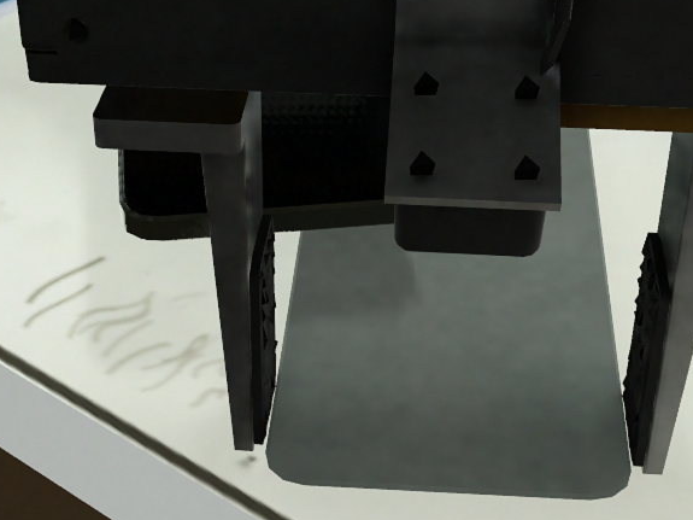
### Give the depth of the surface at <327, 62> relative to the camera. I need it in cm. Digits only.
25.2

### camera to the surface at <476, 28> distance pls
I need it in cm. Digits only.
24.4

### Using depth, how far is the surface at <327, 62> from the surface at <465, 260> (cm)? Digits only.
12.1

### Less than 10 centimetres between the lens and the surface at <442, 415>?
No.

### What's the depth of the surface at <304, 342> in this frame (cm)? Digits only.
33.7

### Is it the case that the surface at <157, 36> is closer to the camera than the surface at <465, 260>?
Yes.

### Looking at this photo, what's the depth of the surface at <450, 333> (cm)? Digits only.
34.0

